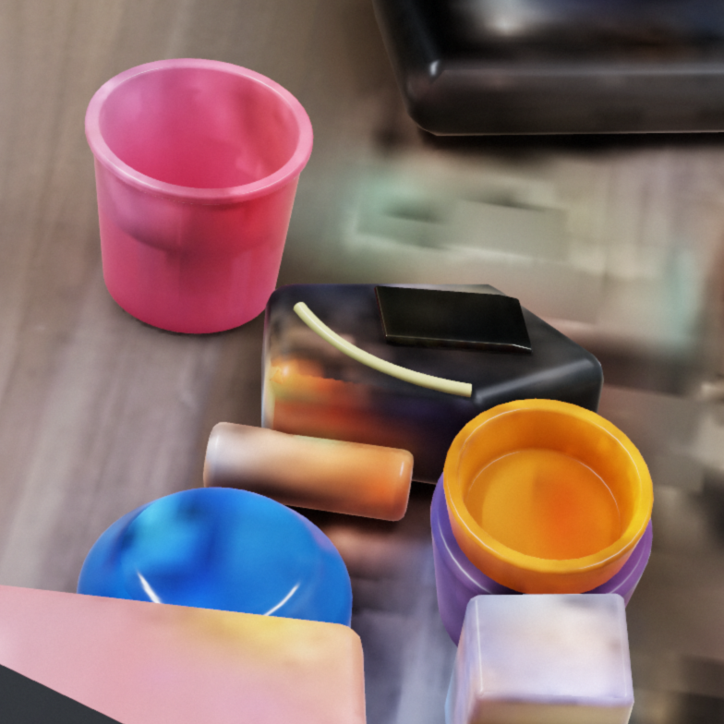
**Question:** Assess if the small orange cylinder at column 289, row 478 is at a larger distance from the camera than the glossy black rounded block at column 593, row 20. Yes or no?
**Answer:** no

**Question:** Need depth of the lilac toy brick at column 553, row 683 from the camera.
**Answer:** 70.9 centimeters

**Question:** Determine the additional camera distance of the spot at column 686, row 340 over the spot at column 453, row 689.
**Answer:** 13.3 centimeters

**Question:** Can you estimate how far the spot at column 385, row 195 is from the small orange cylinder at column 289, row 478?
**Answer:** 14.6 centimeters

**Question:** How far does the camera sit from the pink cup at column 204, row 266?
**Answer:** 83.7 centimeters

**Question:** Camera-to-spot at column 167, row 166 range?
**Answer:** 88.0 centimeters

